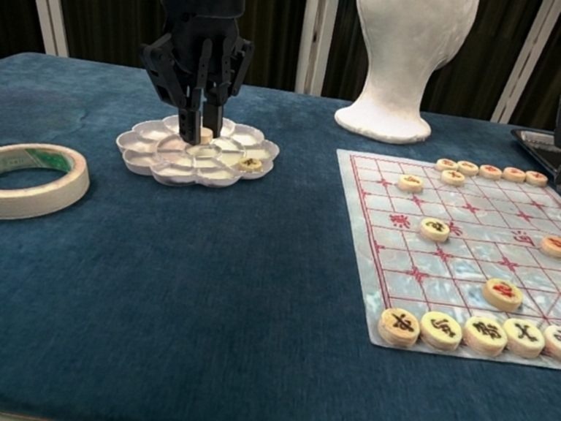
What's the 3D distance the surface at (513, 302) to the masking tape roll located at (79, 183)? Tell me briefly.
About 35.1 centimeters, straight-line.
Between the surface at (548, 205) and the surface at (542, 140), what's the distance? Tell me briefly.
Roughly 22.5 centimeters.
What's the distance to the masking tape roll located at (79, 183) from the camera position? Tell me briefly.
32.6 centimeters, roughly.
Now find how far the surface at (168, 162) is from the surface at (438, 193). Answer in a sentence.
My estimate is 29.0 centimeters.
Between the surface at (186, 165) and the surface at (183, 163), what's the distance? Tell me briefly.
Around 0.6 centimeters.
50 centimeters: is the surface at (183, 163) farther than that from the camera? Answer yes or no.
no
Identify the one closer to the camera: the surface at (513, 302) or the surface at (168, 162). Answer in a sentence.
The surface at (513, 302) is closer to the camera.
Estimate depth: the surface at (548, 205). Tell me briefly.
Somewhere near 43.1 centimeters.
